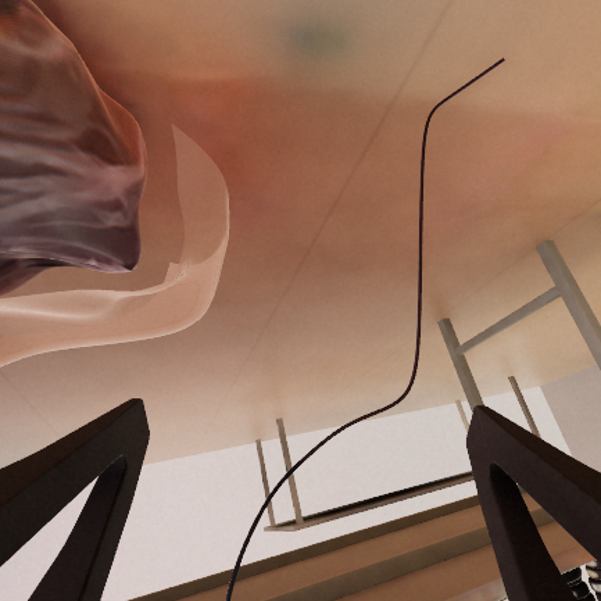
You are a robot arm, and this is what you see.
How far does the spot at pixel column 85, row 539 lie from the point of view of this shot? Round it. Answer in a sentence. The distance between the lens and the spot at pixel column 85, row 539 is 4 in.
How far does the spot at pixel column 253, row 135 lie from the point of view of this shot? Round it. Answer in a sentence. The distance between the lens and the spot at pixel column 253, row 135 is 27 in.
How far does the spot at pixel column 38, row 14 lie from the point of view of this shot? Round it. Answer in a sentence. The distance between the lens and the spot at pixel column 38, row 14 is 15 in.
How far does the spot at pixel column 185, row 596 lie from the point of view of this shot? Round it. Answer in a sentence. The distance between the lens and the spot at pixel column 185, row 596 is 44 in.
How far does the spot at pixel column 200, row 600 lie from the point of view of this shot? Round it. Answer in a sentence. The distance between the lens and the spot at pixel column 200, row 600 is 40 in.
